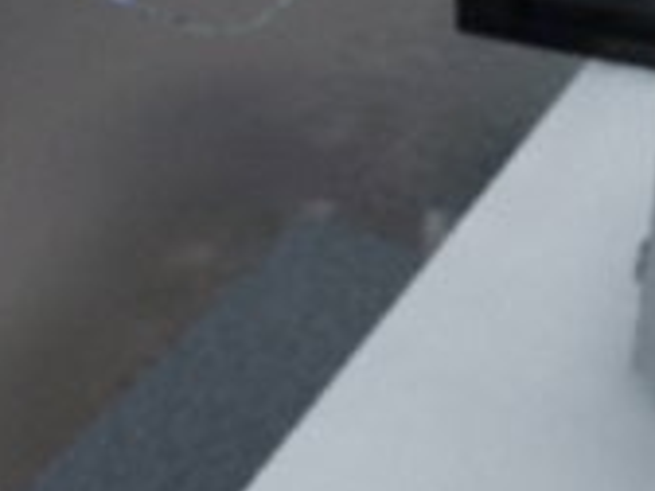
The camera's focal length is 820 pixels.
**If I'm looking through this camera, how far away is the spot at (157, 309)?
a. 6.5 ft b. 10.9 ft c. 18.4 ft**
a

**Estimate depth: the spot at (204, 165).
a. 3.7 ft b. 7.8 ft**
b

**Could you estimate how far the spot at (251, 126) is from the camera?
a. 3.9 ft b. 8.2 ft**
b

